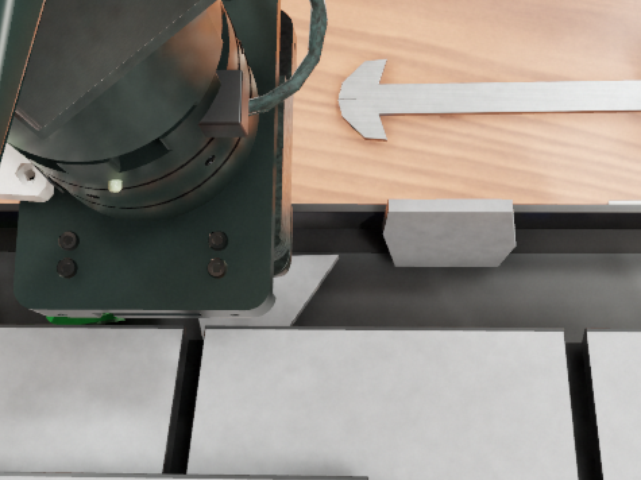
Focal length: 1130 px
Comparing how far the surface at 618,464 and the light grey block at 435,229 are from the camera, the nearer is the surface at 618,464.
The surface at 149,200 appears at a camera distance of 27 cm.
Of the surface at 332,50 and the surface at 444,418, the one farther from the camera is the surface at 332,50.
Out of the surface at 555,391 and the surface at 486,15, closest to the camera is the surface at 555,391.
From where the picture was taken, the surface at 427,77 is about 50 cm away.
A string stretched from the surface at 618,464 to the light grey block at 435,229 would measure 10 cm.
